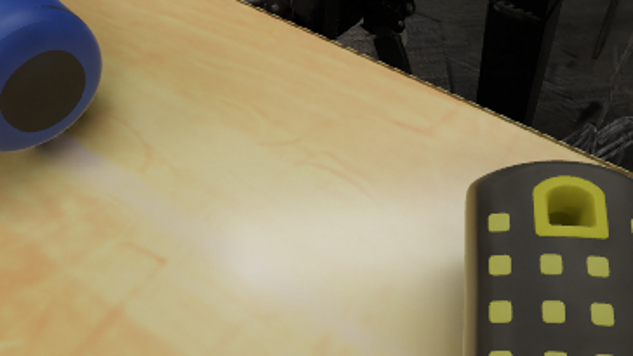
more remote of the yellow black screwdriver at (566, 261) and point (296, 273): point (296, 273)
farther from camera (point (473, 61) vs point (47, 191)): point (473, 61)
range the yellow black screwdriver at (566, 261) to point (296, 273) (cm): 5.4
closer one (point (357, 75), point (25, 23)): point (25, 23)
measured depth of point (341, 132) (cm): 13.5
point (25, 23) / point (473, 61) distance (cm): 121.2
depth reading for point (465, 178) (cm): 12.5
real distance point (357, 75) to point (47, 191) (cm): 6.9
